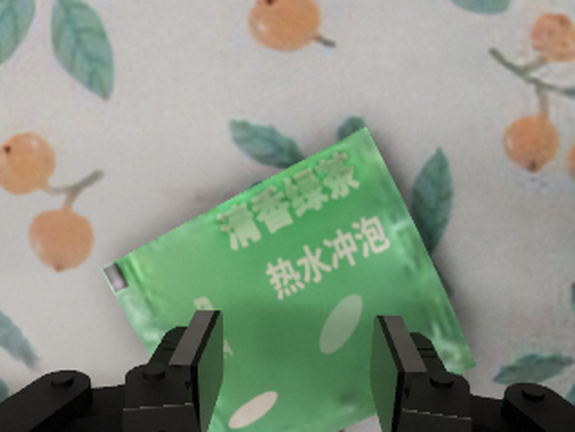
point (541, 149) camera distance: 0.174 m
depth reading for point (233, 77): 0.173 m
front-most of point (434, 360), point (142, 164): Point (434, 360)
